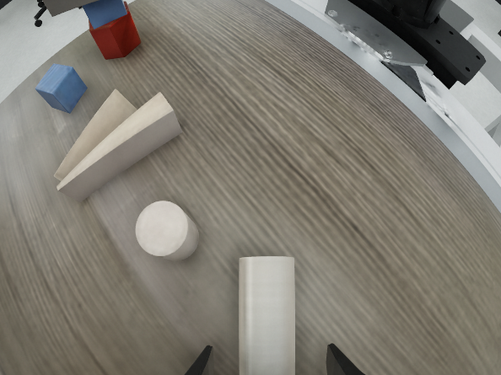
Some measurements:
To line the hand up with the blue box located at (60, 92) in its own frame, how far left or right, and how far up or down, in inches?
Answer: left: 6.4 in, then up: 6.1 in
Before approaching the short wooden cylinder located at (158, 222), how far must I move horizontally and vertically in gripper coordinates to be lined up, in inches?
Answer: left: 2.2 in, then up: 2.4 in
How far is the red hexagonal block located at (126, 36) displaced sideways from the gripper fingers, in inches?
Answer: left: 4.7 in
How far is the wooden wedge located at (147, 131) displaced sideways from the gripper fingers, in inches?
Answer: left: 2.9 in
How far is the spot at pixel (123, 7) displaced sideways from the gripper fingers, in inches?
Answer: left: 4.5 in
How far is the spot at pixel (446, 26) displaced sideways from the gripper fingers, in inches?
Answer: right: 8.0 in
